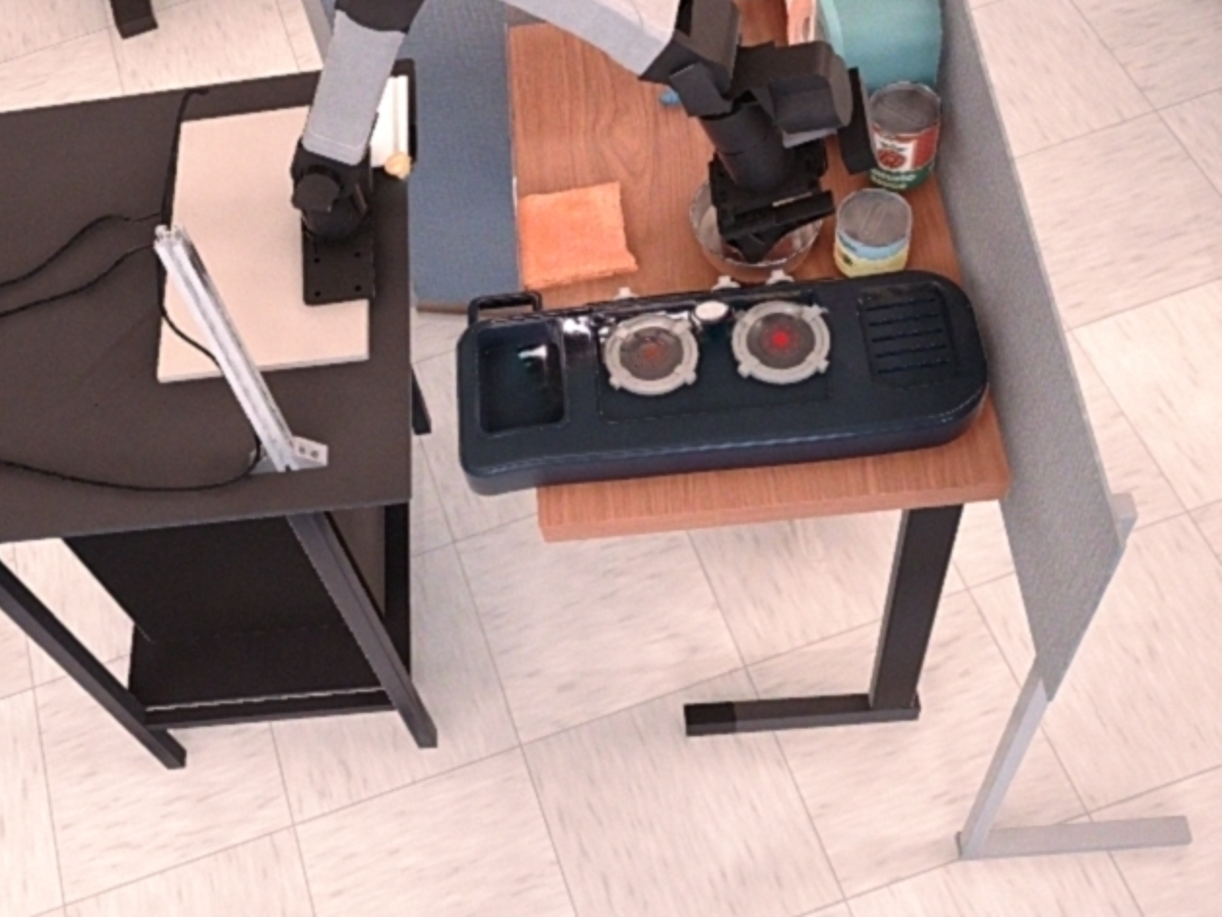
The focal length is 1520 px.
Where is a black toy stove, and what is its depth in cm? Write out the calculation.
Position in the image: (585, 372)
Edges: (456, 399), (982, 344)
Span in pixels = sqrt((982 - 456)**2 + (399 - 344)**2) = 529 px
True span ~ 45.0 cm
Distance = focal length * true span / span in pixels = 1520 * 45.0 / 529 = 129.3 cm
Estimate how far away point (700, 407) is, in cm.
130.0
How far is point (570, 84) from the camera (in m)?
1.57
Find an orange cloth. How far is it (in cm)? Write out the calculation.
Position in the image: (597, 249)
Edges: (520, 244), (623, 228)
Span in pixels = sqrt((623 - 520)**2 + (244 - 228)**2) = 104 px
True span ~ 9.9 cm
Distance = focal length * true span / span in pixels = 1520 * 9.9 / 104 = 144.7 cm
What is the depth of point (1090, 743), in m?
1.84
